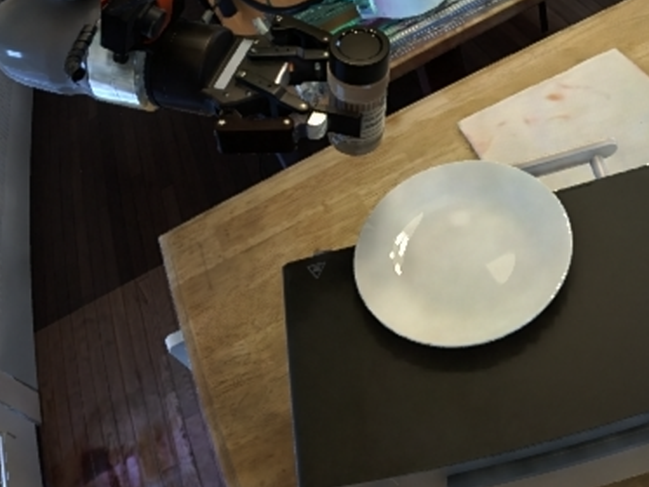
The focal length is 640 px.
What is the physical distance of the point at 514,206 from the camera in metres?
0.50

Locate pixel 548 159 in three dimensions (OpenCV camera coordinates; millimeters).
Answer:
(191, -71, 517)

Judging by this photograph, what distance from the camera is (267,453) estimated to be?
68.5 cm

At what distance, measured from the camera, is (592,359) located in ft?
1.38

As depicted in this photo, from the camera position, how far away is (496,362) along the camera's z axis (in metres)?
0.44

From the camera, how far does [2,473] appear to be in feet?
5.41

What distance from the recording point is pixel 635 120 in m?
0.76

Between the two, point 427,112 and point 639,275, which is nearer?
point 639,275

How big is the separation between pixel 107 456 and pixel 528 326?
1.69m

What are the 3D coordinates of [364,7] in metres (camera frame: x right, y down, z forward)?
(0.067, -0.408, 1.056)

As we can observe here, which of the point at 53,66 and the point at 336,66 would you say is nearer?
the point at 336,66

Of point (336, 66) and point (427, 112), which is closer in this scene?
point (336, 66)

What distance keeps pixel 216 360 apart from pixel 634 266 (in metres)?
0.51

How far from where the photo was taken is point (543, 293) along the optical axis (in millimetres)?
442

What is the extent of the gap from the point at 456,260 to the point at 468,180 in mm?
75

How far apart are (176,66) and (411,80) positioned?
6.251 ft

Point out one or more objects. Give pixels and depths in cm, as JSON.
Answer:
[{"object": "white plate", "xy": [456, 287], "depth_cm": 48.5}, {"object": "container", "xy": [350, 94], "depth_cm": 44.5}]

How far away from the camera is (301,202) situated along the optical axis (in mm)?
870
